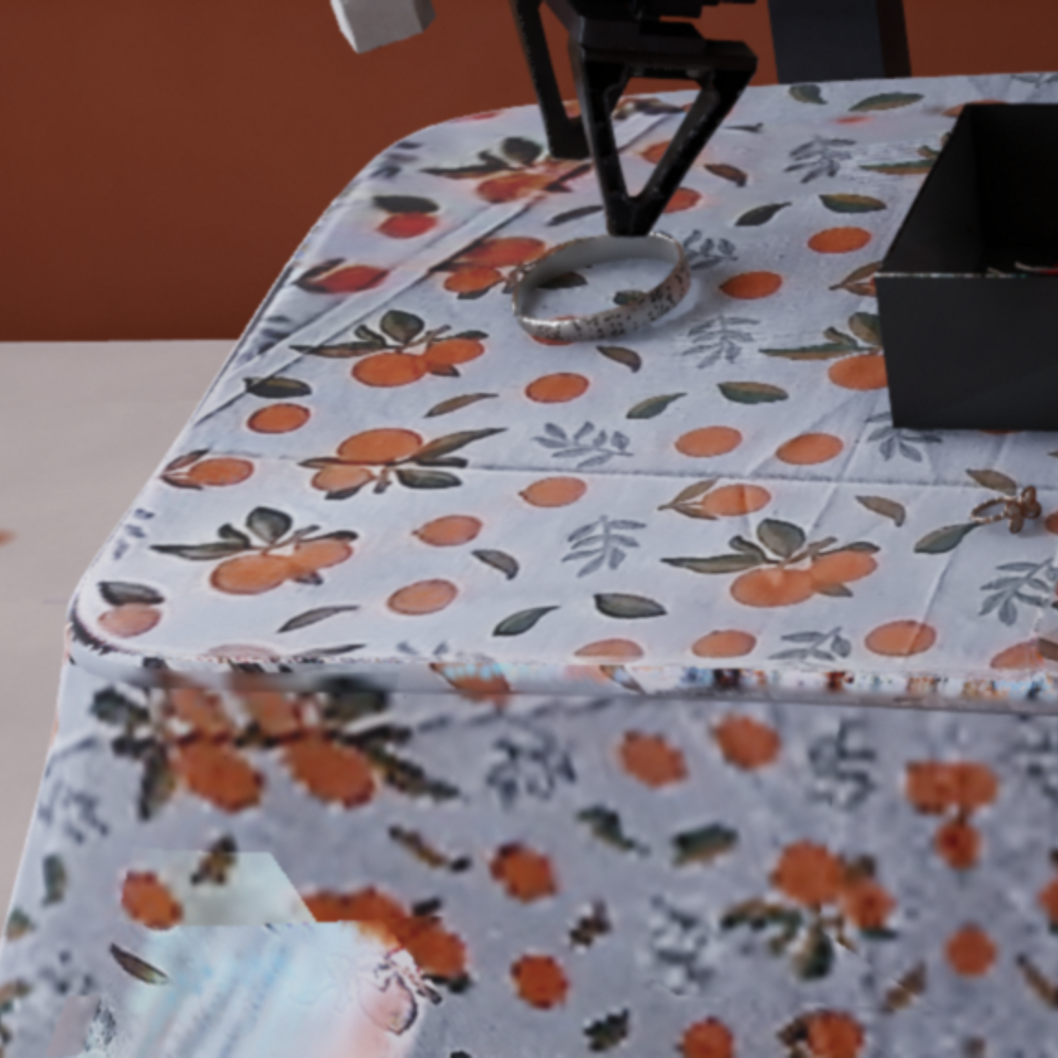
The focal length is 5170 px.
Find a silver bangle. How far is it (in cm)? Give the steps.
Position in the image: (568, 329)
Endpoints: (510, 305), (690, 269)
Size in pixels = sqrt((690 - 510)^2 + (305 - 269)^2) = 184 px
Actual size: about 6.6 cm
Distance = focal length * actual size / size in pixels = 5170 * 6.6 / 184 = 185.4 cm
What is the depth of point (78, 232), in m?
2.556
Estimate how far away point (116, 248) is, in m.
2.555
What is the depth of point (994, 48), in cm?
237.7
